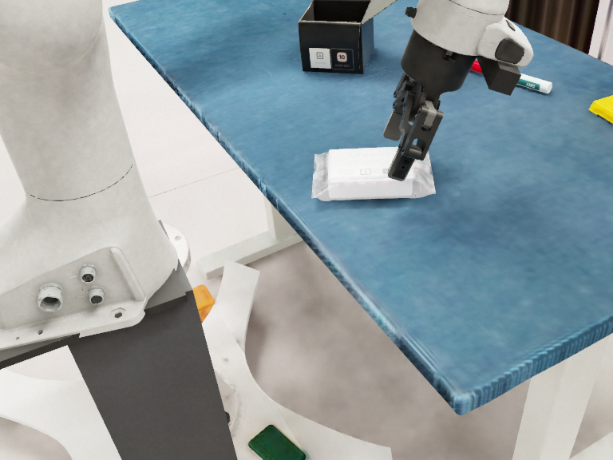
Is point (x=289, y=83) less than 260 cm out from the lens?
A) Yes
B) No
A) Yes
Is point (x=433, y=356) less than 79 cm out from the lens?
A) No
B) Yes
B) Yes
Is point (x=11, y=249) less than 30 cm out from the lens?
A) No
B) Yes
A) No
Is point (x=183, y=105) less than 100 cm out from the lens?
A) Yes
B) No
B) No
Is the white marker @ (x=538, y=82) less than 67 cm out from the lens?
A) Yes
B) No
B) No
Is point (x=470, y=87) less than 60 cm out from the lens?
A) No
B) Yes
A) No
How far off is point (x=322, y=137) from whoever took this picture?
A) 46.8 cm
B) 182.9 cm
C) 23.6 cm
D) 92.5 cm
D) 92.5 cm
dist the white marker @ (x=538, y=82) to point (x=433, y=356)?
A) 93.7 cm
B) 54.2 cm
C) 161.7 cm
B) 54.2 cm
